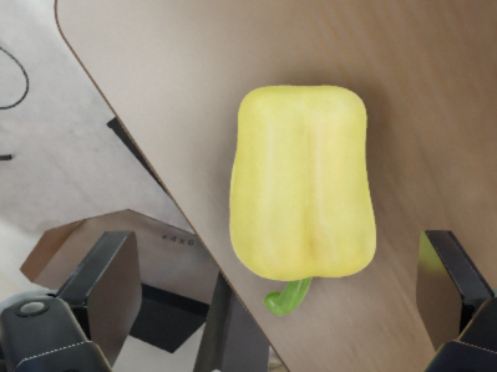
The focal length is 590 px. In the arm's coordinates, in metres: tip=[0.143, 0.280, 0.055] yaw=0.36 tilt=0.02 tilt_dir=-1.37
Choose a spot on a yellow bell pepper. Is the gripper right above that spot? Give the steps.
Yellow bell pepper: at (298, 202)
Going straight down, the gripper lands at: (280, 245)
Offset right in the image ≈ 0.005 m
Offset up in the image ≈ 0.012 m
Image right, in the arm's axes = (cos(yaw), sin(yaw)) = (cos(0.36), sin(0.36)) = (0.936, 0.352)
Image up, in the arm's axes = (-sin(yaw), cos(yaw)) = (-0.352, 0.936)
Move = offset right × image right + offset up × image up = 0.005 × (0.936, 0.352) + 0.012 × (-0.352, 0.936) = (0.000, 0.013) m
Goal = tip + move = (0.143, 0.280) + (0.000, 0.013) = (0.143, 0.293) m
Distance to move = √(0.000² + 0.013²) = 0.013 m
Lined up (within 0.02 m)? 0.013 < 0.02, so yes
